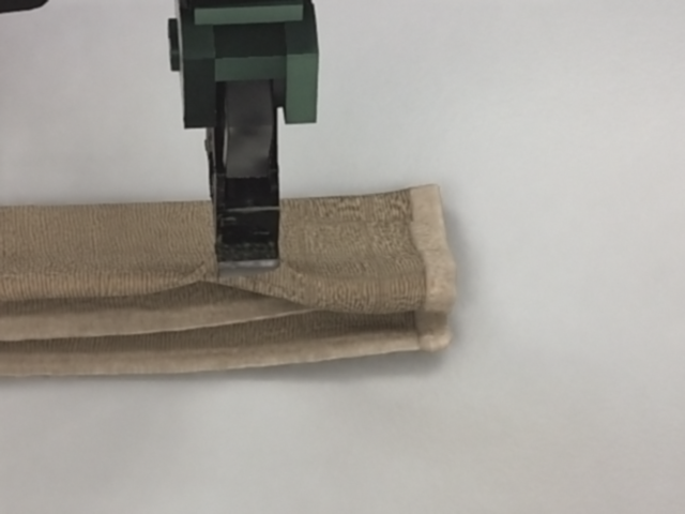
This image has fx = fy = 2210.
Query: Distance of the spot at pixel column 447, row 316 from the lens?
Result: 42.4 inches
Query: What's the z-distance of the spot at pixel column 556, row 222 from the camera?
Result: 43.7 inches
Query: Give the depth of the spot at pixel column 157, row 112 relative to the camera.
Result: 44.5 inches
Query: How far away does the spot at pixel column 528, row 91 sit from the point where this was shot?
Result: 45.2 inches
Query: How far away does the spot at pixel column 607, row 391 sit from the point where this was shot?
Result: 41.8 inches
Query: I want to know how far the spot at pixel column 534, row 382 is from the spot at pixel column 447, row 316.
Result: 2.1 inches
